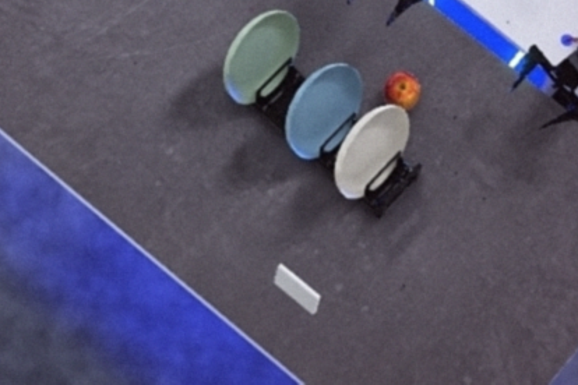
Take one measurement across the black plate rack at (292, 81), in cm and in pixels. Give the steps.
Actual span: about 11.5 cm
Opposite edges: (265, 119), (301, 75)
Span in pixels = sqrt((301 - 265)^2 + (119 - 75)^2) = 57 px
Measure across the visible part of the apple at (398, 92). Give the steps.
Actual span: about 6.9 cm
Opposite edges: (383, 92), (419, 92)
Span in pixels = 419 - 383 = 36 px
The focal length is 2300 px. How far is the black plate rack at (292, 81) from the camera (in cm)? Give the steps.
Depth = focal length * actual span / span in pixels = 2300 * 11.5 / 57 = 464.0 cm
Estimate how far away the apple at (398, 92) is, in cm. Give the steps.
Depth = focal length * actual span / span in pixels = 2300 * 6.9 / 36 = 440.8 cm
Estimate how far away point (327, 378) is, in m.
4.273
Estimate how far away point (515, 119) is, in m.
4.502
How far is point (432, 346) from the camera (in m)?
4.309
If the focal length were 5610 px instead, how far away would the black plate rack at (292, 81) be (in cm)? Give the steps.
Depth = focal length * actual span / span in pixels = 5610 * 11.5 / 57 = 1131.8 cm
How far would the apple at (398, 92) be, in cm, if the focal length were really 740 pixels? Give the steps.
Depth = focal length * actual span / span in pixels = 740 * 6.9 / 36 = 141.8 cm
